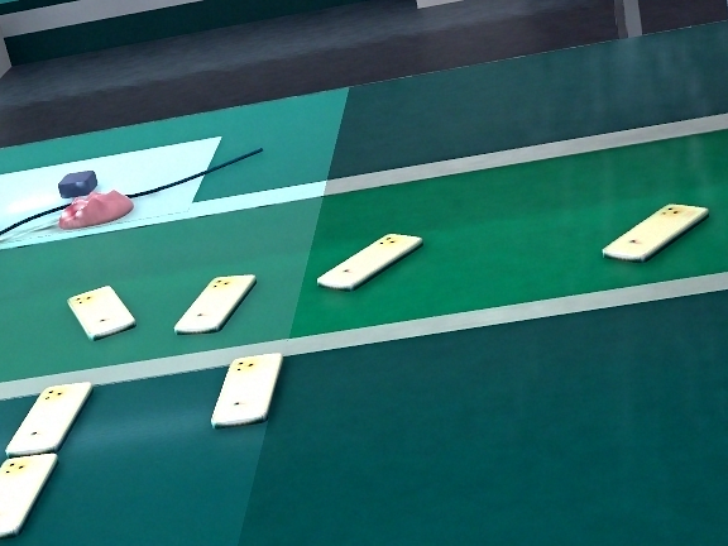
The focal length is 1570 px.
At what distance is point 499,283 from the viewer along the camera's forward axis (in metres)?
1.526

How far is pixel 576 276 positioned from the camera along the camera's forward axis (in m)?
1.507

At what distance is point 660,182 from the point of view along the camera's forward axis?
5.540ft

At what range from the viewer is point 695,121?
6.036 feet

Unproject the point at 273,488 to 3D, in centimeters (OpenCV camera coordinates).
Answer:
(-7.1, 17.0, 124.1)

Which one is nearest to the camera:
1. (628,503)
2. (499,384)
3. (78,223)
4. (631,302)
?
(628,503)

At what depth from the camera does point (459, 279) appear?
1.554 meters

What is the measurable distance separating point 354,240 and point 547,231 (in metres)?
0.217

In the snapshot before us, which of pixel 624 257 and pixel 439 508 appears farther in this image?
pixel 624 257

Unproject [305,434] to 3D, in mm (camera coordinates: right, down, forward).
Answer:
(-49, 135, 1315)

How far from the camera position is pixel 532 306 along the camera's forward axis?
146.0cm

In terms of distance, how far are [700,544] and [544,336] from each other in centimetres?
36.5

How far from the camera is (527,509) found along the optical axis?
114.0cm

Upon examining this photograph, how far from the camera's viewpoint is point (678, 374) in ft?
4.212

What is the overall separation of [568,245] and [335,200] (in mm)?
358

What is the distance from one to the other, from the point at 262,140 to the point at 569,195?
550mm

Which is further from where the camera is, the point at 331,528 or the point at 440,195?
the point at 440,195

